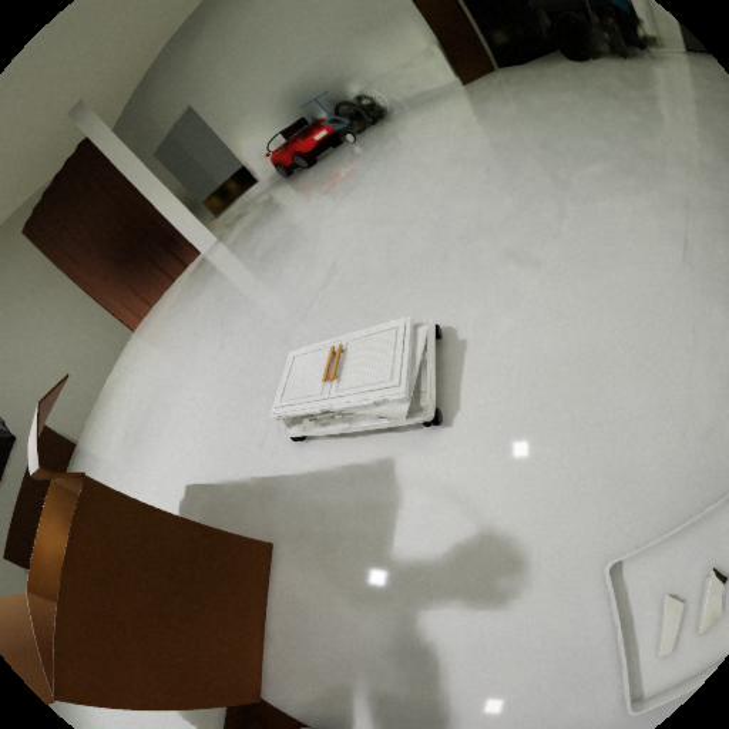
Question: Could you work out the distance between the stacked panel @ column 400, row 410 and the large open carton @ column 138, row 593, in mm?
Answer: 588 millimetres or so.

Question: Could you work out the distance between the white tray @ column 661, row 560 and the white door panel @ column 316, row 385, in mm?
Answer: 749 millimetres or so.

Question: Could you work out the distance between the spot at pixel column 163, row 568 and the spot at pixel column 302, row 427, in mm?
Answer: 450 millimetres or so.

